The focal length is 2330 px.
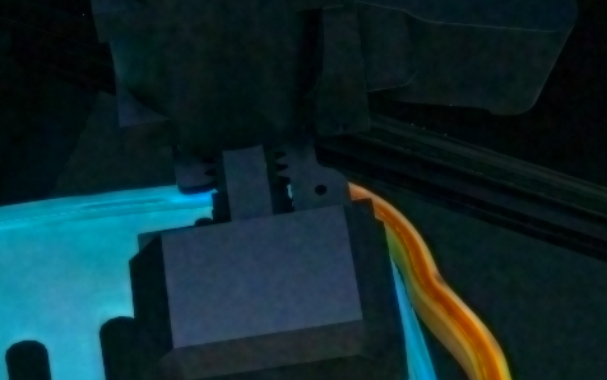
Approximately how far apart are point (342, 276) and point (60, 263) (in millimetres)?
229

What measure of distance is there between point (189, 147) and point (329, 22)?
5.2cm

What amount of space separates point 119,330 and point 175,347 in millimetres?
342

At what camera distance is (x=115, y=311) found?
0.77 meters

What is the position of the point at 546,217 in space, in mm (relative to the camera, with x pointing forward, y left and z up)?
(884, -91, -10)

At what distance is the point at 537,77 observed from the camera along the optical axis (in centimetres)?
57.1

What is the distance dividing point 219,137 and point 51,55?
1.260ft

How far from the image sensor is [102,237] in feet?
2.44

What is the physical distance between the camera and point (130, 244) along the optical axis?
2.453 ft

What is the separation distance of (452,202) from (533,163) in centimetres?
3.4

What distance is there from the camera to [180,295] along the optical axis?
538 mm

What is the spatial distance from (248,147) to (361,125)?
2.8 centimetres

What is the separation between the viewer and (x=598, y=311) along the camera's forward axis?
0.87 meters

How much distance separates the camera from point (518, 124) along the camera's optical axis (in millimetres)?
898

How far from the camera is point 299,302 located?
0.53 m

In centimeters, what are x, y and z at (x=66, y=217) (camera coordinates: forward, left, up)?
(73.7, 7.5, -0.9)

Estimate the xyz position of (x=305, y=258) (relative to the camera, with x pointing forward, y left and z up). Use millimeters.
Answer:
(541, 0, -16)

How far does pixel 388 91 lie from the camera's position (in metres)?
0.57
